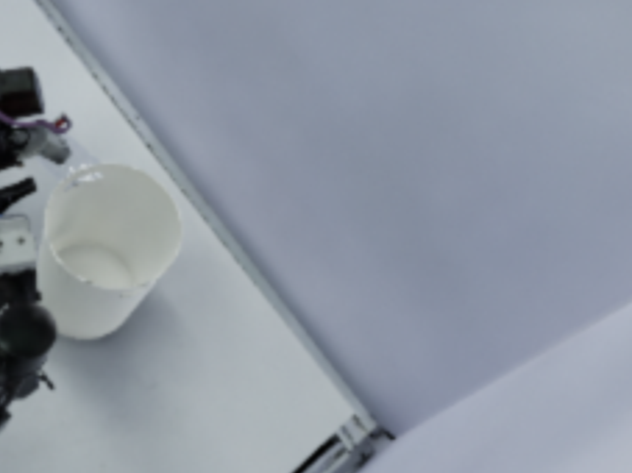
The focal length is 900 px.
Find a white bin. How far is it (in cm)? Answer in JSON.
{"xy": [132, 215], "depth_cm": 138.4}
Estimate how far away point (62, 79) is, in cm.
163.3
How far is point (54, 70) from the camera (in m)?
1.64
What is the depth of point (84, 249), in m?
1.47
